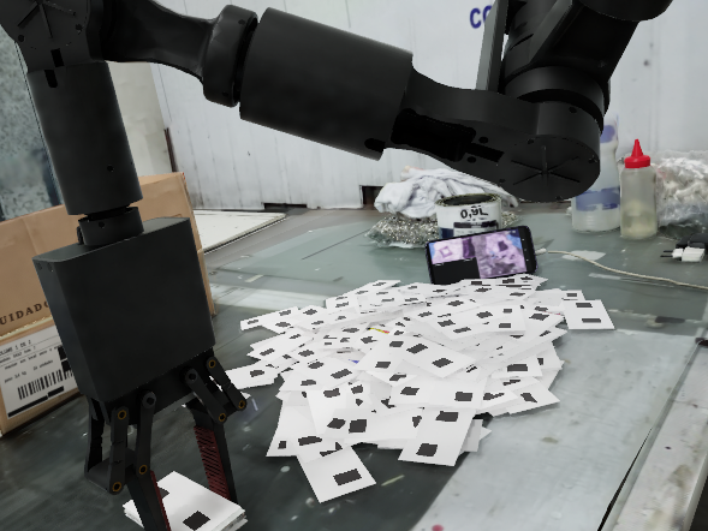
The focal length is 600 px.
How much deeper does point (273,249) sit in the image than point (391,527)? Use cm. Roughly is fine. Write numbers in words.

Eighty-eight centimetres

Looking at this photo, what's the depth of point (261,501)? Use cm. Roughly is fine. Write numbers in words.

Fifty centimetres

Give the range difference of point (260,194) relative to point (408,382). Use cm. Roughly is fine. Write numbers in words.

One hundred twenty-four centimetres

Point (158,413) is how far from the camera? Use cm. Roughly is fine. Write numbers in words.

Forty centimetres

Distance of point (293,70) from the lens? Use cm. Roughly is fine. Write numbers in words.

Thirty-five centimetres

